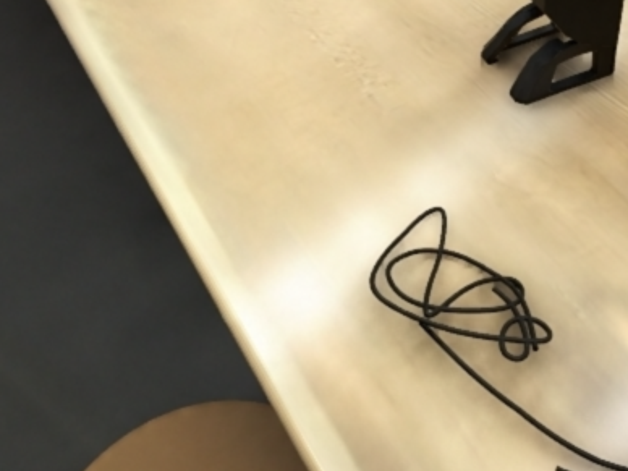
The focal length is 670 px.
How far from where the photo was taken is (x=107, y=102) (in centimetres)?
48.2

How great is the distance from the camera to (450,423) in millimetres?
309

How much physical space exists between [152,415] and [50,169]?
0.818 meters

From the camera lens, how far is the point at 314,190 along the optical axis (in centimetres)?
40.5

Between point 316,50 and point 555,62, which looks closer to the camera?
point 555,62

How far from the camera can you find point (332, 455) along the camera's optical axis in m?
0.309

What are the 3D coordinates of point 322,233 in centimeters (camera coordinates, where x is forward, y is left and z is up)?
(38.5, -0.6, 0.1)

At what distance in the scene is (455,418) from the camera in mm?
310

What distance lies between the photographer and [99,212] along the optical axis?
1.750 meters

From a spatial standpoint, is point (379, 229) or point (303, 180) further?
point (303, 180)

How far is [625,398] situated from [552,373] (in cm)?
3.5

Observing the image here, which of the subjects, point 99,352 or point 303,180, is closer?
point 303,180

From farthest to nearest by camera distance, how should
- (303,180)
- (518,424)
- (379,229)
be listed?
(303,180) → (379,229) → (518,424)

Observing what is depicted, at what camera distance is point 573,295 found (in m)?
0.338

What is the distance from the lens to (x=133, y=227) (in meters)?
1.704

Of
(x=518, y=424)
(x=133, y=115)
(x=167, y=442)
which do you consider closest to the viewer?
(x=518, y=424)

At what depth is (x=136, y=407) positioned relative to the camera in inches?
55.76

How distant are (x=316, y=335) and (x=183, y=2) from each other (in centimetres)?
32.2

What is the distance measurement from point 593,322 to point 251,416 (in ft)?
1.397

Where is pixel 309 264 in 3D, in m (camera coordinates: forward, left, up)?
(0.374, 0.002, -0.016)

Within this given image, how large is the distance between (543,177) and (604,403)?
0.141 m

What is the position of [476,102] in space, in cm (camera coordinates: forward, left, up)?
(42.9, -10.7, 8.7)

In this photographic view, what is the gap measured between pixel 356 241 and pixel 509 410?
0.125 metres
